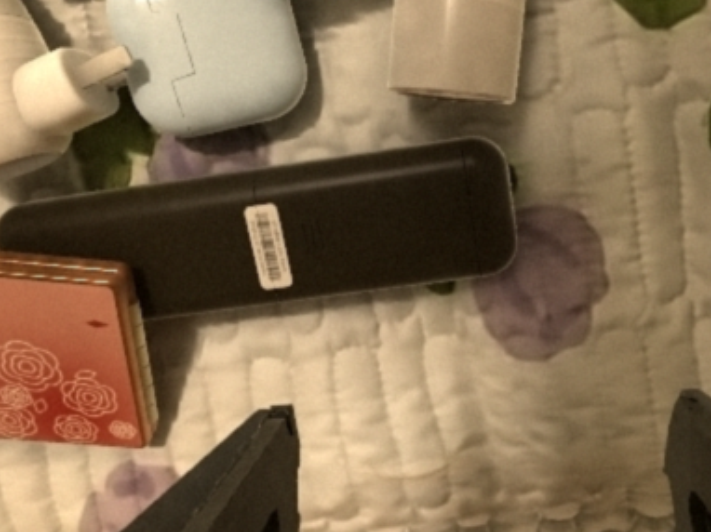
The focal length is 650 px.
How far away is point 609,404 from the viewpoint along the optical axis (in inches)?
7.77

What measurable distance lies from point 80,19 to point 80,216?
0.066 m

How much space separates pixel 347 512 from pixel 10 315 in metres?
0.120

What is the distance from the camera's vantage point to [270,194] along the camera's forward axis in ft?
0.616

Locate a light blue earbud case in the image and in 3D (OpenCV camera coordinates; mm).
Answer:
[237,67], at (-33, -57, 190)

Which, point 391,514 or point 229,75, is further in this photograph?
point 391,514

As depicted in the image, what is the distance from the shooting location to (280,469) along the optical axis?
0.093 metres

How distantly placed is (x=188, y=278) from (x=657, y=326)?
142 millimetres

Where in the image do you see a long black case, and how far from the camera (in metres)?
(220,227), 0.193 metres

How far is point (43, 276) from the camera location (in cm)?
18.9

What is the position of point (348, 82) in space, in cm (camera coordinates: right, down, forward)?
(-0.2, -5.9, 21.0)

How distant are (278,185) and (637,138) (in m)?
0.106

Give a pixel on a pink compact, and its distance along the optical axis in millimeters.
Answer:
(69, 371), 210 millimeters

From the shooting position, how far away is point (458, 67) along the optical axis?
0.161m

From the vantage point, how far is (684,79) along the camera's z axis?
17.6 cm

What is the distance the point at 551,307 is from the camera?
198mm

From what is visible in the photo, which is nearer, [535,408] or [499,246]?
[499,246]

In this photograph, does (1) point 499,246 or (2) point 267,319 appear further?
(2) point 267,319

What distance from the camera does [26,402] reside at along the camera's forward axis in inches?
8.67

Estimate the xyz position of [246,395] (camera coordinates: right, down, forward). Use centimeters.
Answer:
(-3.6, 4.3, 23.2)
